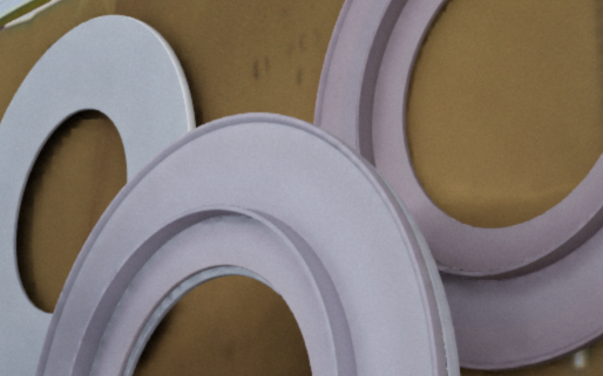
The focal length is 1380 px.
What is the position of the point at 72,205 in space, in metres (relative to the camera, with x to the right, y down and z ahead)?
(-0.114, 0.009, 0.686)

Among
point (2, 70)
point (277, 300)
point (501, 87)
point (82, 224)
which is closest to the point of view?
point (501, 87)

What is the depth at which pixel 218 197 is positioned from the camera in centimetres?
43.3

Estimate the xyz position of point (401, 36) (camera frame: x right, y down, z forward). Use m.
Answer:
(0.038, -0.057, 0.521)

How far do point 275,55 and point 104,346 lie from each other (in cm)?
17.2

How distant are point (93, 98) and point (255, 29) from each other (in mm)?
112

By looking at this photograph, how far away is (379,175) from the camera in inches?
15.25

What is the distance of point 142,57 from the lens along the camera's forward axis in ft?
2.116

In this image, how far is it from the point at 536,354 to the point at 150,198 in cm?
13.7

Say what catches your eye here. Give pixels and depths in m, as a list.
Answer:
- pale lilac ring [350,274]: 0.380 m

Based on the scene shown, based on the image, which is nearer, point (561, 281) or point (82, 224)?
point (561, 281)

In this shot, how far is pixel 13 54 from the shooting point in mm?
768

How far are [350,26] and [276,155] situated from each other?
14.3 cm

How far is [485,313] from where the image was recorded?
46.2cm

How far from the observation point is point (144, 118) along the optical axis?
2.075 ft

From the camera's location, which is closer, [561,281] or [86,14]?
[561,281]

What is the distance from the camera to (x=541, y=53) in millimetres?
471

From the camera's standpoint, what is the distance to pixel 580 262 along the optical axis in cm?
43.7
